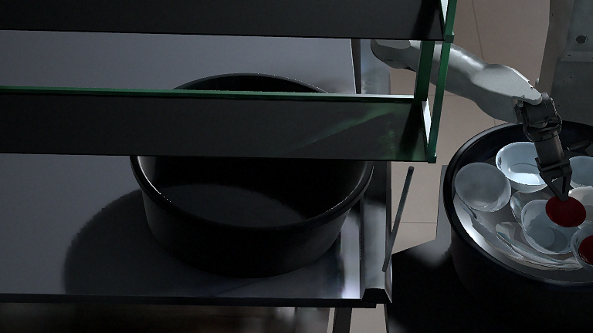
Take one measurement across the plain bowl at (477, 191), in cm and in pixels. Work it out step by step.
Physical size ≈ 13.4 cm
Opposite edges: (454, 187), (510, 187)
Size in pixels = 510 − 454 = 56 px
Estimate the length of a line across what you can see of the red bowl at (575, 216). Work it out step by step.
Physical size ≈ 9.2 cm
Opposite edges: (546, 211), (586, 211)
Size in pixels = 586 − 546 = 40 px
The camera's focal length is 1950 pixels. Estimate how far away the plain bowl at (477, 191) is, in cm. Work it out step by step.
Depth = focal length × physical size / size in pixels = 1950 × 13.4 / 56 = 466.6 cm
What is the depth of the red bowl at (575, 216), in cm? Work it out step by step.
Depth = focal length × physical size / size in pixels = 1950 × 9.2 / 40 = 448.5 cm
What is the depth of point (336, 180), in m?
4.568
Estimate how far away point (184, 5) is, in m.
3.887
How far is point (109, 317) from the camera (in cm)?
534.1
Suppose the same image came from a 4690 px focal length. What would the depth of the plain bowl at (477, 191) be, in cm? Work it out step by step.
Depth = focal length × physical size / size in pixels = 4690 × 13.4 / 56 = 1122.2 cm
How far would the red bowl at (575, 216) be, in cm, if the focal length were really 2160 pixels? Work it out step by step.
Depth = focal length × physical size / size in pixels = 2160 × 9.2 / 40 = 496.8 cm
